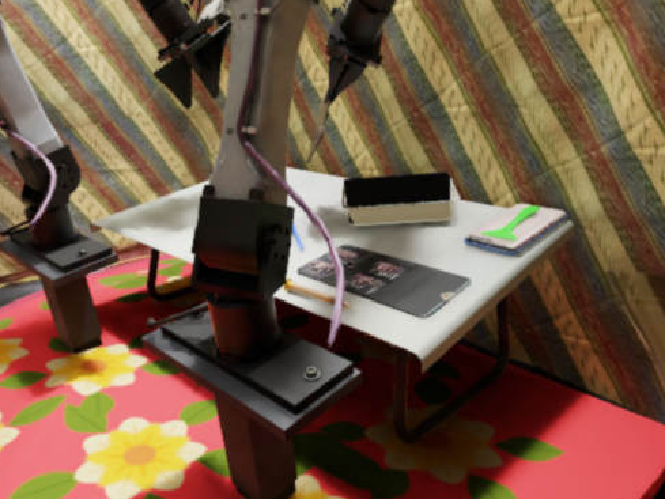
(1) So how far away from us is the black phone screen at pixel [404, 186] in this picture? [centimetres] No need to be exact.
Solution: about 84 cm
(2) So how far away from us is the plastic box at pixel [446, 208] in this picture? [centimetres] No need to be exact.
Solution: about 85 cm
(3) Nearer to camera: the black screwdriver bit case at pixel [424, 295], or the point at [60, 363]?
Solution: the black screwdriver bit case at pixel [424, 295]
